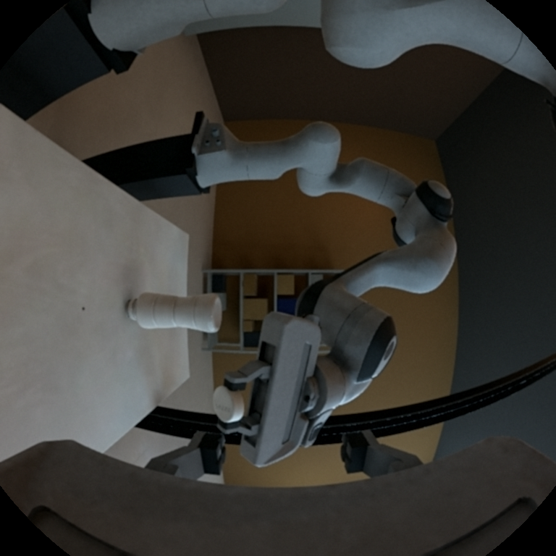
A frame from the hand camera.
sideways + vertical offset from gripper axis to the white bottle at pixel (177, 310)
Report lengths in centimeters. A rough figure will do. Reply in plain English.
I'd say 17 cm left and 5 cm up.
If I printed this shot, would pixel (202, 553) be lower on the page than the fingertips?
Yes.
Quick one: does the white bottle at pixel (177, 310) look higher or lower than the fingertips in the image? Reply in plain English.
In the image, the white bottle at pixel (177, 310) appears higher than the fingertips.
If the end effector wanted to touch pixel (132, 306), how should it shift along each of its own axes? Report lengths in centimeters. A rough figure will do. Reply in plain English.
Move the gripper 26 cm left, 6 cm up and 26 cm forward.
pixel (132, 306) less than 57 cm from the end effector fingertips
Yes
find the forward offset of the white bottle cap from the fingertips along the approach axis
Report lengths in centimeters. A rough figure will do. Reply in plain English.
The white bottle cap is 10 cm ahead.
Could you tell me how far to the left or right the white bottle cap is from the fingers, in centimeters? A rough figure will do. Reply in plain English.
It's 5 cm left.
